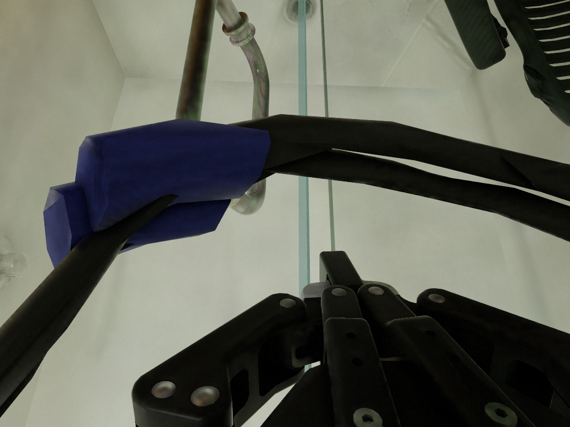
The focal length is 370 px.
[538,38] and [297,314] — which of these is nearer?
[297,314]

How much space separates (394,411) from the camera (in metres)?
0.072

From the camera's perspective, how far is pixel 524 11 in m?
0.680

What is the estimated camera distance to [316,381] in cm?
8.8

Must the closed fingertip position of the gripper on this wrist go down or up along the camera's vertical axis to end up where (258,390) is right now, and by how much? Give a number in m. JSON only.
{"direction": "down", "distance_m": 0.026}

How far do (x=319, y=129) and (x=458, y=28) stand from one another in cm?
73.8

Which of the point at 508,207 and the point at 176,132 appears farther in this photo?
the point at 508,207

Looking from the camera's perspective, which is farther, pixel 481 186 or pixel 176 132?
pixel 481 186

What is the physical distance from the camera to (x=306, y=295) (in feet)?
0.440

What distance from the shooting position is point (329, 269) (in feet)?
0.487

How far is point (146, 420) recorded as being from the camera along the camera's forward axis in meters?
0.078

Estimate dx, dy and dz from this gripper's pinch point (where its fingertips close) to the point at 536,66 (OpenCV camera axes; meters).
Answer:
(0.402, -0.275, 0.466)

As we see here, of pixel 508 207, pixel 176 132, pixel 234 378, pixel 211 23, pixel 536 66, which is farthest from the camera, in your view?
pixel 536 66

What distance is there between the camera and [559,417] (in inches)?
3.11

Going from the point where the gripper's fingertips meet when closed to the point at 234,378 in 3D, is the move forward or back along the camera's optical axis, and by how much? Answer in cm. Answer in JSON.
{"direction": "back", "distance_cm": 6.6}

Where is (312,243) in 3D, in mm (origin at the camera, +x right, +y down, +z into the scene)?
(97, 107, 1335)

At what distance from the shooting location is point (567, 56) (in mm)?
642

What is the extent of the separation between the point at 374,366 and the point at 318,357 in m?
0.041

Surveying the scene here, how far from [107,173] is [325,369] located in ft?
0.265

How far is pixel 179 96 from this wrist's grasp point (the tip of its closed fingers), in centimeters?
18.5

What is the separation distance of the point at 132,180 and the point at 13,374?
0.016 m

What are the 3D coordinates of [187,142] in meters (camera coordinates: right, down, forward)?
(-0.009, -0.006, 0.032)

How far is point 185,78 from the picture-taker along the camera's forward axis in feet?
0.923

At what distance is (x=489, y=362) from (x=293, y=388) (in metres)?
0.069

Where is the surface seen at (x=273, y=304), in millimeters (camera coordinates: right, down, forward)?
(-4, 29, 117)

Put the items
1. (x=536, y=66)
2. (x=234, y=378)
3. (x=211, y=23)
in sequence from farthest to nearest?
(x=536, y=66) → (x=211, y=23) → (x=234, y=378)

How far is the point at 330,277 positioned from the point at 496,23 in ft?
2.430
